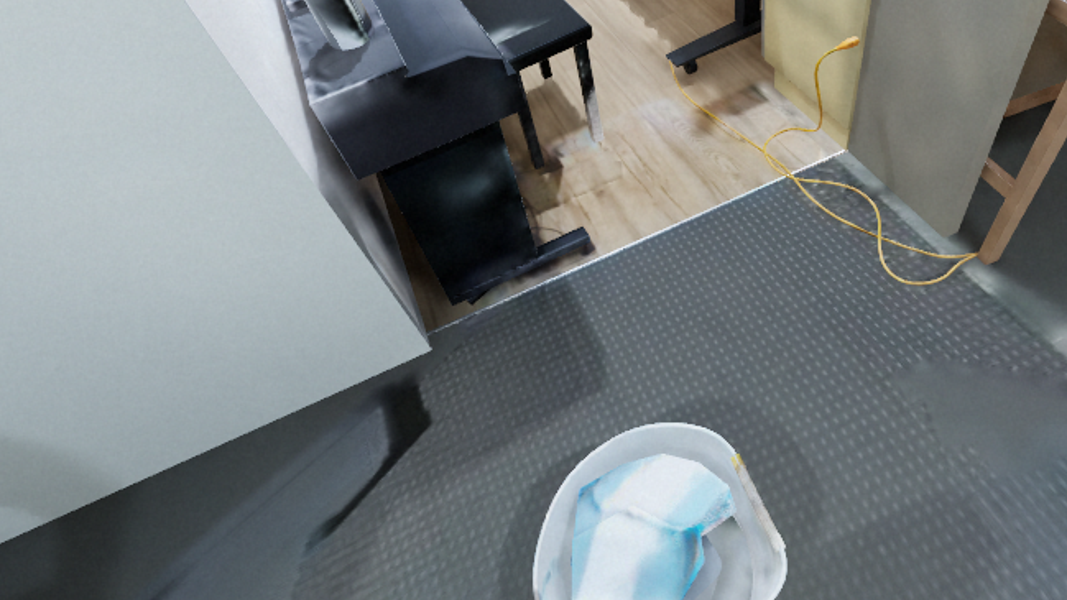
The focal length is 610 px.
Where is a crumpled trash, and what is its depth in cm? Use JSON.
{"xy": [628, 484], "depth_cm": 111.2}
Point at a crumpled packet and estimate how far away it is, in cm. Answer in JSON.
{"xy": [635, 572], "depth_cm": 99.6}
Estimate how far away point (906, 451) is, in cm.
132.4
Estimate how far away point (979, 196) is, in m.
1.66
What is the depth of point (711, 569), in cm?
100.7
